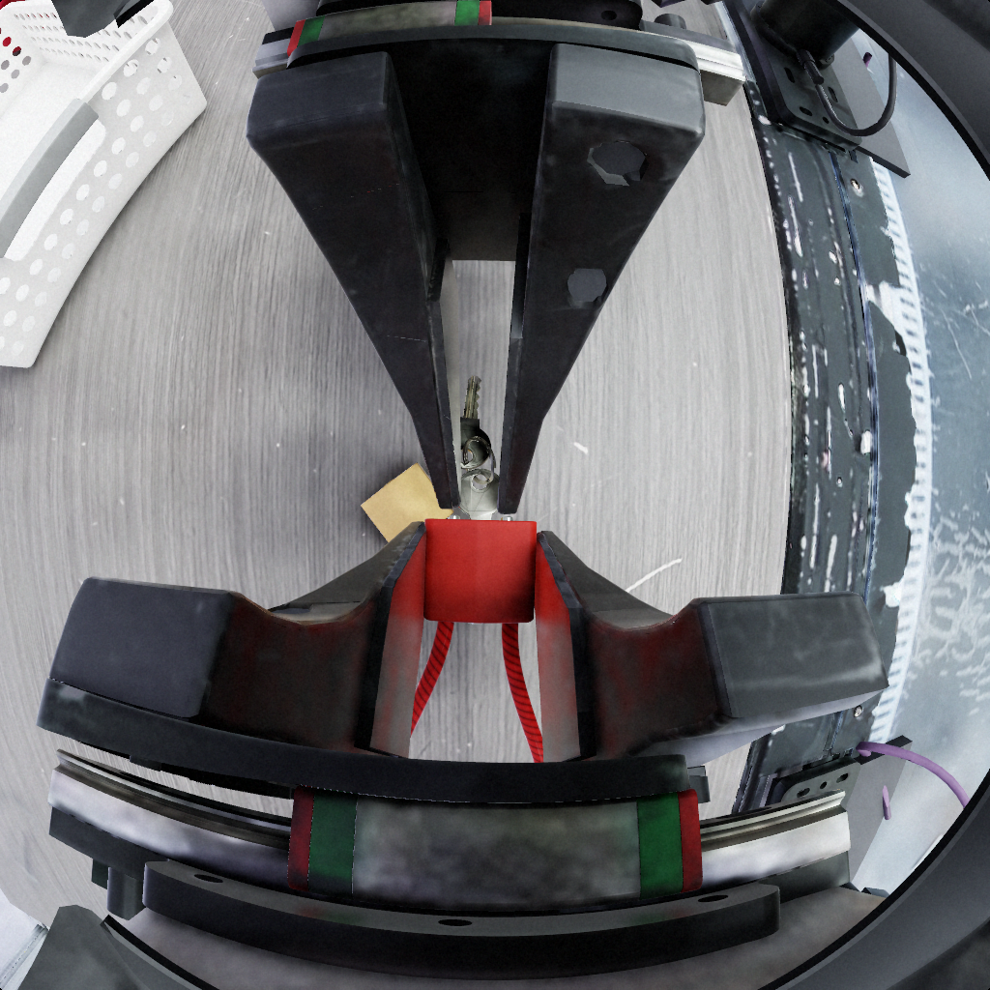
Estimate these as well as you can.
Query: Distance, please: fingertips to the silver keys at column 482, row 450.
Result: 2.3 cm
